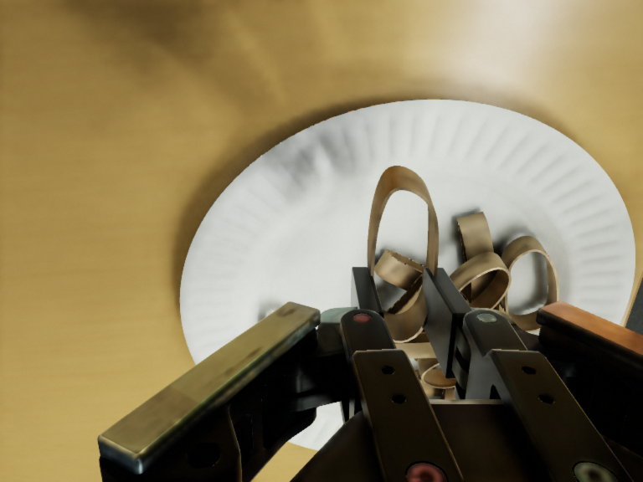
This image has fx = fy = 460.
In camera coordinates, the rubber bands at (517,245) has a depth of 222 mm.
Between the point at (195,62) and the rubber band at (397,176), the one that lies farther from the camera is the point at (195,62).
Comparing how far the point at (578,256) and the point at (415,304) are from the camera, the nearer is the point at (415,304).
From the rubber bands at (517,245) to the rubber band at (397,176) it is 110 mm.
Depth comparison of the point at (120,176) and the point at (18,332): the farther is the point at (18,332).
